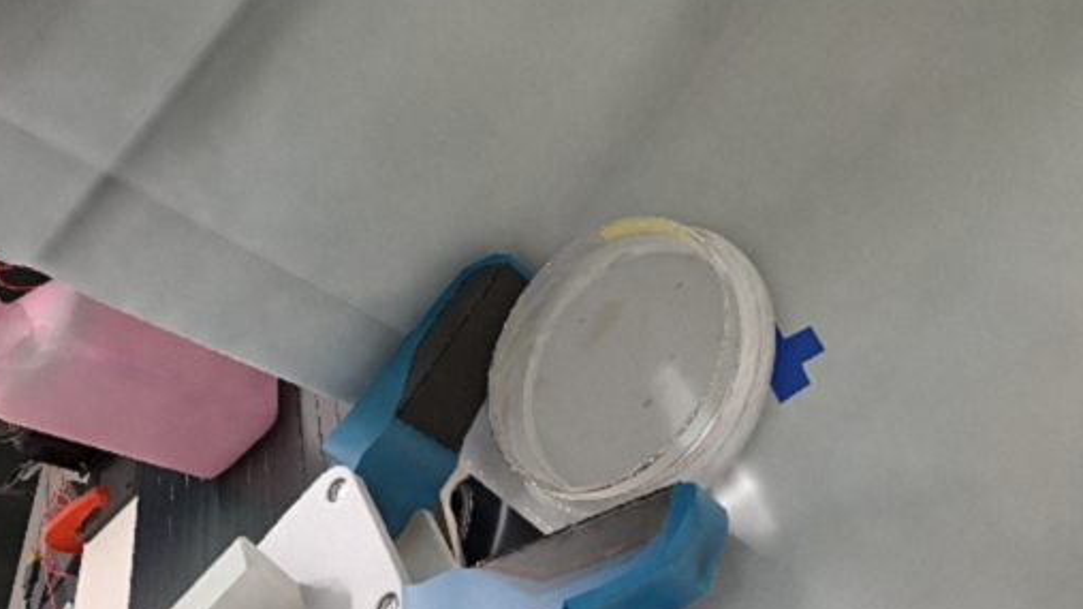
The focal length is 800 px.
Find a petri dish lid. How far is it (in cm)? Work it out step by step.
Position in the image: (654, 302)
Edge pixels: (547, 493), (681, 225)
Size in the image = √((681 - 547)² + (493 - 225)²) = 300 px
Actual size ≈ 9.0 cm
Distance from the camera = focal length × actual size / size in the image = 800 × 9.0 / 300 = 24.0 cm
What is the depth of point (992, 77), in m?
0.25
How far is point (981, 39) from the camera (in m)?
0.26
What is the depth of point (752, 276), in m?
0.25
